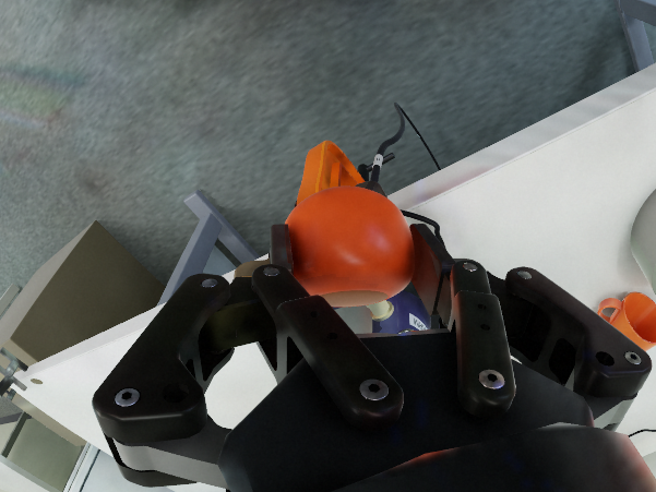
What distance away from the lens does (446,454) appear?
0.047 meters

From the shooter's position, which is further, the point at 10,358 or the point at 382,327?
the point at 10,358

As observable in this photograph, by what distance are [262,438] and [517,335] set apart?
9.9 centimetres

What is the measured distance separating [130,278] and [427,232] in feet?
4.788

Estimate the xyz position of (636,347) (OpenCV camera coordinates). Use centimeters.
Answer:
(8.7, 2.8, 9.5)

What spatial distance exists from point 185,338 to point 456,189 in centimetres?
25.1

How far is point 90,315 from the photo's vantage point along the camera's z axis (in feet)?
3.932

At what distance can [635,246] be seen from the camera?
30.3 cm

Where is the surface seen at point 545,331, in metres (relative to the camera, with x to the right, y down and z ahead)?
(0.073, 0.028, 0.128)

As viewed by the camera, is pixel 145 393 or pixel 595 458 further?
pixel 145 393

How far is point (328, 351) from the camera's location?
87 millimetres

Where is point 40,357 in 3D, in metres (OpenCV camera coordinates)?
(-0.811, 0.328, 0.988)

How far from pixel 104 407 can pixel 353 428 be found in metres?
0.049

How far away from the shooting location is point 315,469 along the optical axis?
67 millimetres

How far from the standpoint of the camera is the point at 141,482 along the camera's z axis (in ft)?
0.262

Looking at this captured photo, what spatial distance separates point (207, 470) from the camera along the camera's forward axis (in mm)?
74

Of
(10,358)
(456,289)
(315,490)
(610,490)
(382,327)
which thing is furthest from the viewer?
(10,358)

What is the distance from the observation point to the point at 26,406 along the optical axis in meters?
1.233

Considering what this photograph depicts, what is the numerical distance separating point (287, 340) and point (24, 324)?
1.237 meters

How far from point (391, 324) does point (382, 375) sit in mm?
233

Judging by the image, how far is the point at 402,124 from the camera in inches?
18.30

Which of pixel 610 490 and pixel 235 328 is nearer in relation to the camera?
pixel 610 490

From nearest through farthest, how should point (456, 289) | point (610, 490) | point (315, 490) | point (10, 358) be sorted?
1. point (610, 490)
2. point (315, 490)
3. point (456, 289)
4. point (10, 358)
